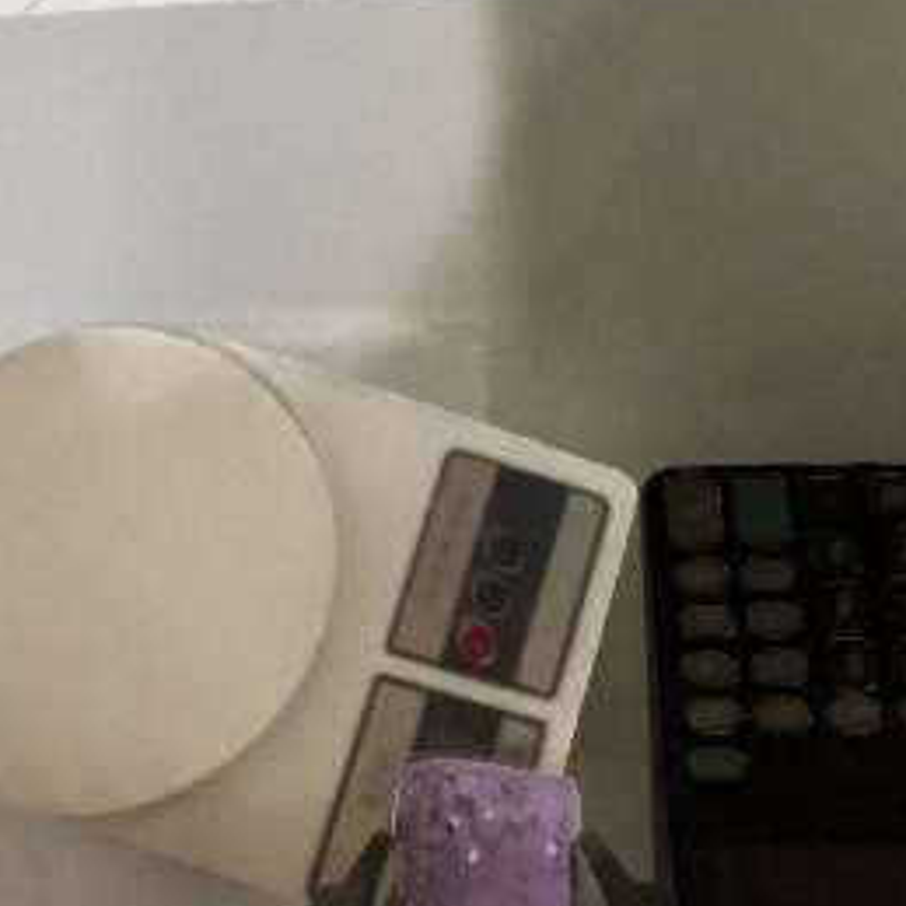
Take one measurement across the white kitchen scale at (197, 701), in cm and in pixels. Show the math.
Physical size ≈ 15.1 cm
Edge pixels: (144, 846), (299, 364)
Size in the image = √((299 − 144)² + (846 − 364)²) = 506 px
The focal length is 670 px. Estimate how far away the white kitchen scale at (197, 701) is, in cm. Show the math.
Distance from the camera = focal length × physical size / size in the image = 670 × 15.1 / 506 = 20.0 cm
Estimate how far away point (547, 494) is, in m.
0.208
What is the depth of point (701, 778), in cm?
19.8
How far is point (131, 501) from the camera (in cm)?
19.7
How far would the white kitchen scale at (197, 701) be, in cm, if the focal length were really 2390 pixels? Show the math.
Distance from the camera = focal length × physical size / size in the image = 2390 × 15.1 / 506 = 71.3 cm
